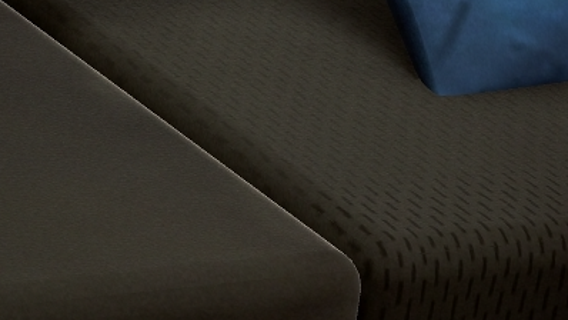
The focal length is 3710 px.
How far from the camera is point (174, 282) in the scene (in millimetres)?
2222

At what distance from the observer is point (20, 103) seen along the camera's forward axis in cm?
246.3

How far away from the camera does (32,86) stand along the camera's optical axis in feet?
8.19

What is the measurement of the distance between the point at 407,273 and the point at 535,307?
0.11 meters

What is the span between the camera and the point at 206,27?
8.670ft

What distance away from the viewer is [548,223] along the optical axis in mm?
2369

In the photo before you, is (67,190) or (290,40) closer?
(67,190)

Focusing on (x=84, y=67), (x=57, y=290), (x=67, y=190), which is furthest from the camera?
(x=84, y=67)

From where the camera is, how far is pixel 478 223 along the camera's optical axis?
2350 millimetres

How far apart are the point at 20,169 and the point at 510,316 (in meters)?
0.32

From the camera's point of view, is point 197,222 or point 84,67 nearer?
point 197,222

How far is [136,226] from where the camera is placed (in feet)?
7.50

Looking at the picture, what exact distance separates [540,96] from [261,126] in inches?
9.28

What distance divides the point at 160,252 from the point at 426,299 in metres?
0.18

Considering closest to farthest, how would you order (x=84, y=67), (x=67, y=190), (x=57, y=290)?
(x=57, y=290) → (x=67, y=190) → (x=84, y=67)

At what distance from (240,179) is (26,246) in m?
0.21

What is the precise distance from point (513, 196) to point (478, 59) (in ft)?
0.72

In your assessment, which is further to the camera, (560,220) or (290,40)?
(290,40)

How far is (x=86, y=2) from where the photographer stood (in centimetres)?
266.1

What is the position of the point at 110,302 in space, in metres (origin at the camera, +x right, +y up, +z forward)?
(-0.102, -0.084, 2.195)

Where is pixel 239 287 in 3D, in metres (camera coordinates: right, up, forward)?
(-0.027, -0.077, 2.241)

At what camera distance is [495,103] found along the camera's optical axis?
2.57 metres

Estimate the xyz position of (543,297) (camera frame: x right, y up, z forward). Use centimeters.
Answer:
(16.5, -8.8, 236.4)
